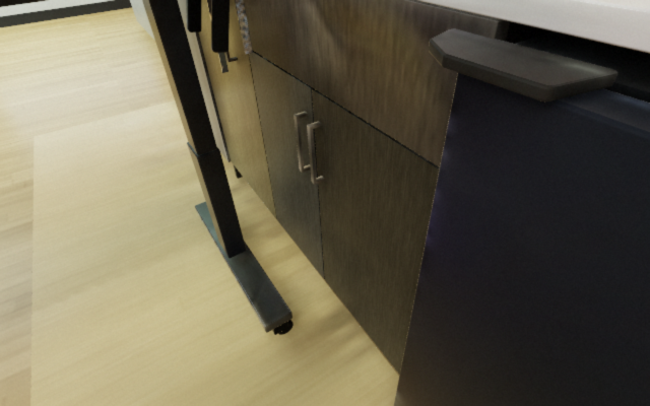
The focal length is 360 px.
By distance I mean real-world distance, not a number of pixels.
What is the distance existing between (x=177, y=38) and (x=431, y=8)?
0.543 meters

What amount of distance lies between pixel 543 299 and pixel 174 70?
750 mm

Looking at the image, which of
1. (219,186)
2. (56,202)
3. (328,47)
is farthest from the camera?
(56,202)

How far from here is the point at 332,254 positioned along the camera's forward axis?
893 millimetres

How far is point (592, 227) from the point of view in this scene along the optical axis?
26.9 cm

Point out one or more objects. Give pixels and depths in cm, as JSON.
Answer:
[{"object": "door", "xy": [278, 128], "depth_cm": 88.8}]

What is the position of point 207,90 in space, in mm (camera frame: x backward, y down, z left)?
(-1348, -415, 434)

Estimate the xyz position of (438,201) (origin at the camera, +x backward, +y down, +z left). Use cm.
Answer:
(-40.7, -0.2, -12.6)

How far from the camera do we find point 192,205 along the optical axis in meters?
1.462

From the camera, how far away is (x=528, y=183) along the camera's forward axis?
0.987 feet

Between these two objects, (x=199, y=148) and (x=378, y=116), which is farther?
(x=199, y=148)

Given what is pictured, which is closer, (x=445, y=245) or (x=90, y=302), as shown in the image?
(x=445, y=245)

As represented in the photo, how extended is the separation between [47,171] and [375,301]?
1.720 m

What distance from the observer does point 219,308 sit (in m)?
1.087

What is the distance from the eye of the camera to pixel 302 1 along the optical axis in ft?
1.916

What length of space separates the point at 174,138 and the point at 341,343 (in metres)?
1.418

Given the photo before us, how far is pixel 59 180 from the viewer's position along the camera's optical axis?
5.384 feet

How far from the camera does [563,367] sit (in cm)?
34.2
